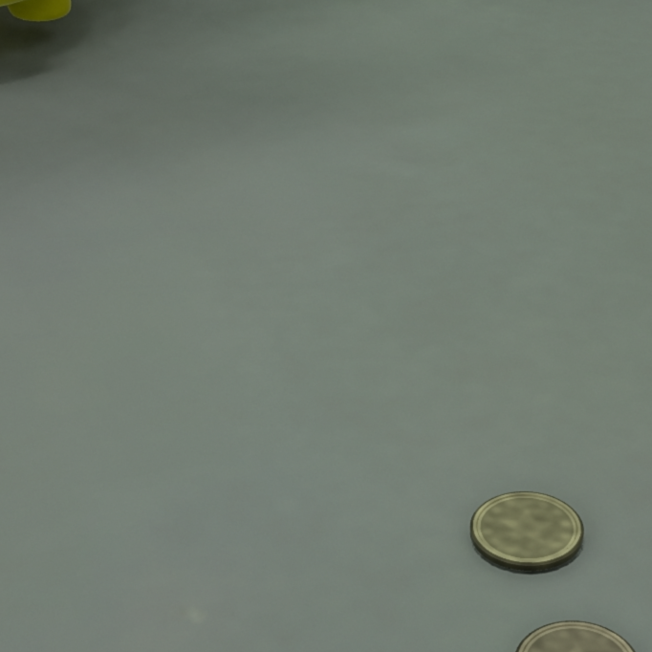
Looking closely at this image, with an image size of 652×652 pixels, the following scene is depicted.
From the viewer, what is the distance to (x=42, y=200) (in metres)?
0.443

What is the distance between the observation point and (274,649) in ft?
0.959

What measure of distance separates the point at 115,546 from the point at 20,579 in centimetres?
2.0

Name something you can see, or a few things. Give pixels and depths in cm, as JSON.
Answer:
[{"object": "gold coin", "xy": [536, 542], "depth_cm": 31.1}]

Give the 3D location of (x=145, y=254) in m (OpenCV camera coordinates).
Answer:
(-0.047, -0.019, 0.415)

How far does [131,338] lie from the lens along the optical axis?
15.03 inches

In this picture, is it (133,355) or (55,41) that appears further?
(55,41)

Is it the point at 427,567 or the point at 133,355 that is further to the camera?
the point at 133,355

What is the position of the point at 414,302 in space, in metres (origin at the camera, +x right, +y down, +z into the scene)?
(0.022, -0.006, 0.390)

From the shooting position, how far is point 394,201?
43.4 centimetres

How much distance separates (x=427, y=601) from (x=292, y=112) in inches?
8.65

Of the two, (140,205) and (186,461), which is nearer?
(186,461)

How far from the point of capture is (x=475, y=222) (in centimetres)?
42.3

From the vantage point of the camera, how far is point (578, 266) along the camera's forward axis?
40.2 centimetres

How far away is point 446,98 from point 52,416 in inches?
7.39

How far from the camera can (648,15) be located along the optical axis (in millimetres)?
536

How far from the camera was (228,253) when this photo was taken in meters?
0.414

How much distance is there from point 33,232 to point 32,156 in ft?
0.152
